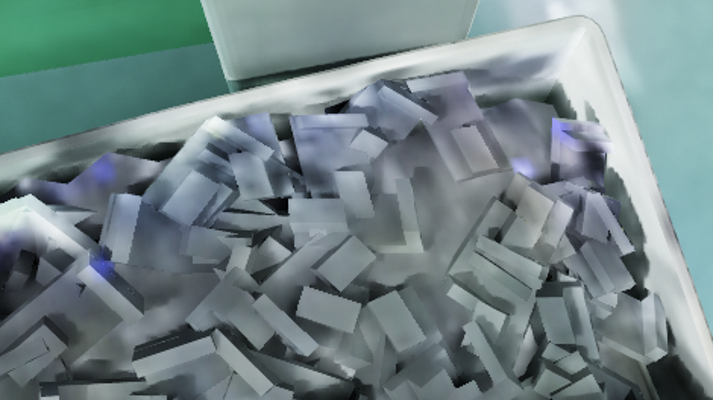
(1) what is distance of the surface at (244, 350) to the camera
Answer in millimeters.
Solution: Estimated at 186 mm.
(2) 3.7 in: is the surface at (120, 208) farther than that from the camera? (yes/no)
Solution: Yes
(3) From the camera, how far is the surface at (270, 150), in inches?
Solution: It's 7.8 in away.
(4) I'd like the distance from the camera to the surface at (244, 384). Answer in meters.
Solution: The surface at (244, 384) sits about 0.185 m away.
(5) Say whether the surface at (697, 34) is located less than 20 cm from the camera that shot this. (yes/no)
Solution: No
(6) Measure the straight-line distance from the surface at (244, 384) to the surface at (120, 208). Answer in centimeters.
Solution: They're about 3.3 cm apart.
